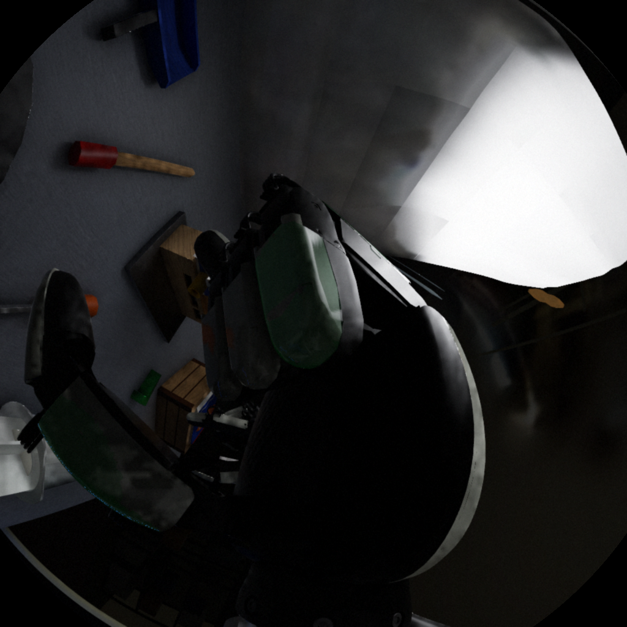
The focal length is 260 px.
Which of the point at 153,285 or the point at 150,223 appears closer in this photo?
the point at 150,223

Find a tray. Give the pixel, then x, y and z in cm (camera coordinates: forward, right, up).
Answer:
(174, 56), at (12.9, -12.3, 22.7)

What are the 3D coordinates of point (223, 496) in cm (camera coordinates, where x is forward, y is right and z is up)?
(6.8, -2.9, -6.0)

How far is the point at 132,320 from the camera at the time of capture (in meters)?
0.29

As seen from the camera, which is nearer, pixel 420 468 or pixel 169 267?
pixel 420 468

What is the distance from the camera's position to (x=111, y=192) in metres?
0.17

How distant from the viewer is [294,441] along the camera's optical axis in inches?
2.97

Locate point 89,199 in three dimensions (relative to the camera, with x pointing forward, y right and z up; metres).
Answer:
(0.150, -0.189, 0.096)

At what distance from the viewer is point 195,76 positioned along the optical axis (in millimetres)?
176

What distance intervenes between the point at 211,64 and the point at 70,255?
0.806 feet

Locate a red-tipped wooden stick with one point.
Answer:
(107, 157)

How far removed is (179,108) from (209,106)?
0.06 m

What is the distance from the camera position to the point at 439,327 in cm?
7.2

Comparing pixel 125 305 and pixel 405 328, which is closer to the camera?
pixel 405 328

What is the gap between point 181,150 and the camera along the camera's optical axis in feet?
0.77

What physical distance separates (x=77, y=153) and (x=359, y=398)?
0.22 m

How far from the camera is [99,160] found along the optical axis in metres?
0.13

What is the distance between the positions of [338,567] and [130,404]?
1.443ft

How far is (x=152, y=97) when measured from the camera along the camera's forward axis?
149 millimetres
